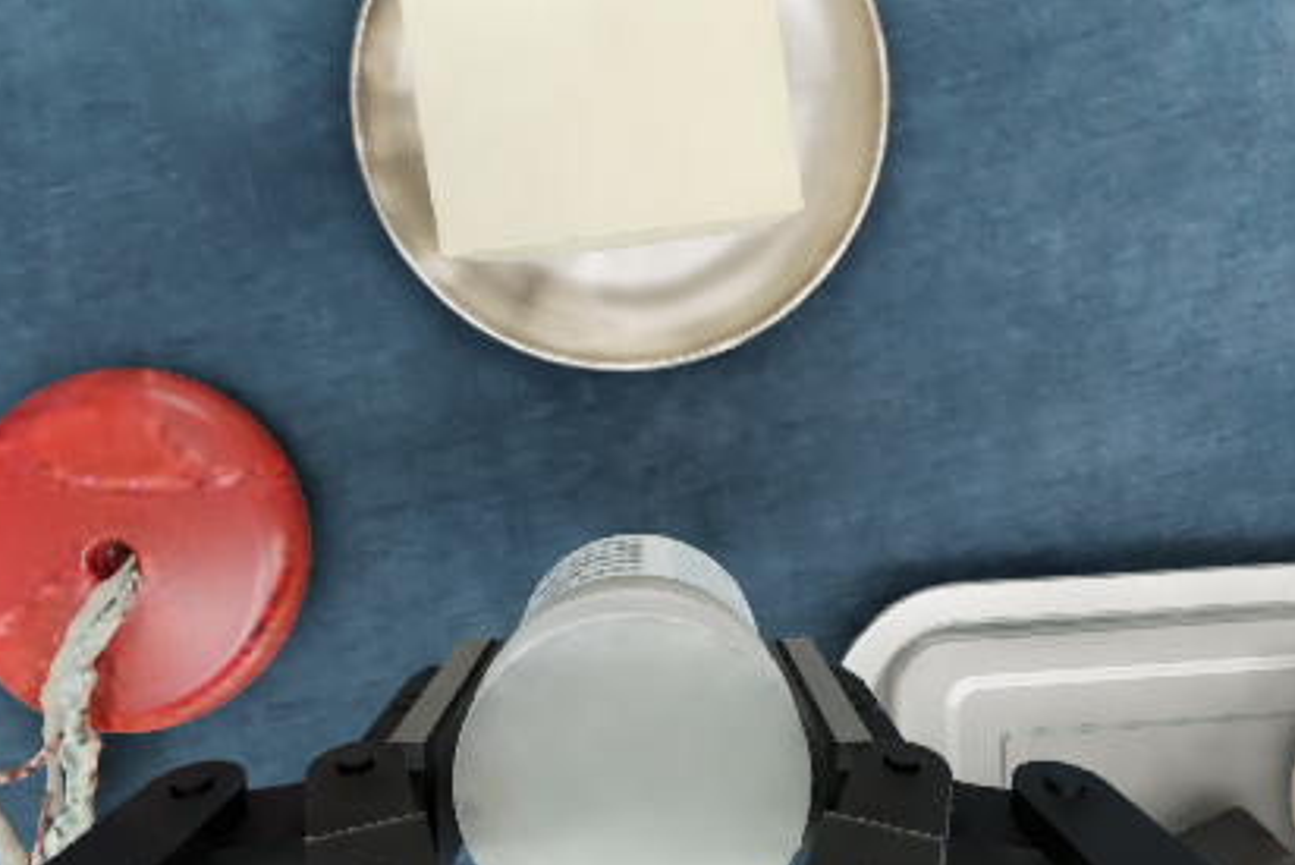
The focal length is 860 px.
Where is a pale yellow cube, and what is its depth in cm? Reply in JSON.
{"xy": [664, 99], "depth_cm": 16.2}
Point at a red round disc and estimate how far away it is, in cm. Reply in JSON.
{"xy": [108, 501], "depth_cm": 22.5}
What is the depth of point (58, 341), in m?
0.236
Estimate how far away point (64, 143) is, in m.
0.231
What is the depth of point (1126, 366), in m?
0.241
